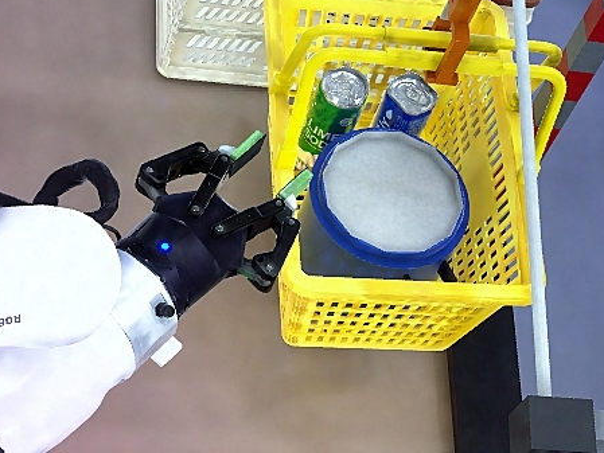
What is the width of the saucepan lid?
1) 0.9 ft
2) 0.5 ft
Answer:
2)
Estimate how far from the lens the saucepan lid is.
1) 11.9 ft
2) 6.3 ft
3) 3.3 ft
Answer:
2)
